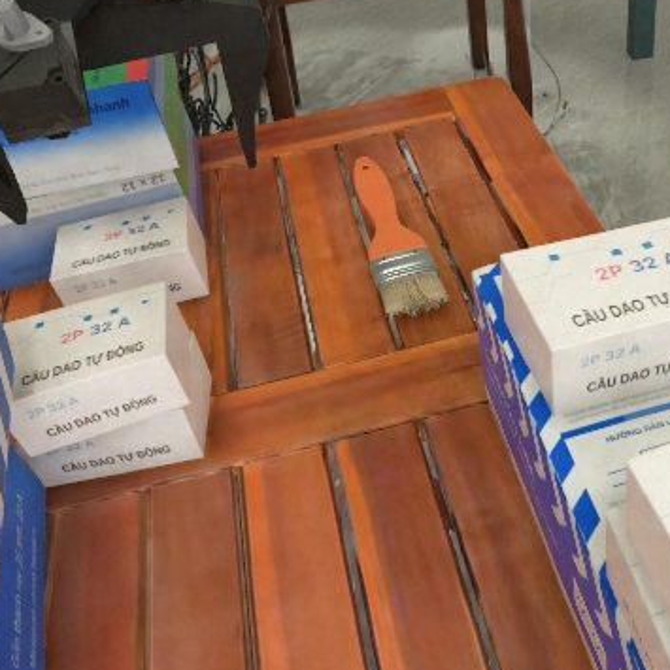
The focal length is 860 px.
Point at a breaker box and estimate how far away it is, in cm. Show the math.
Pixel: (569, 302)
Opposite edges: (610, 230), (650, 390)
Apparent span = √((650 − 610)² + (390 − 230)²) = 165 px
Physical span ≈ 6.1 cm
Distance from the camera = focal length × physical span / apparent span = 860 × 6.1 / 165 = 31.8 cm
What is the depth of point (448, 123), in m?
0.62
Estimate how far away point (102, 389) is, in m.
0.36
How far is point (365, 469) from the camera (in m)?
0.40
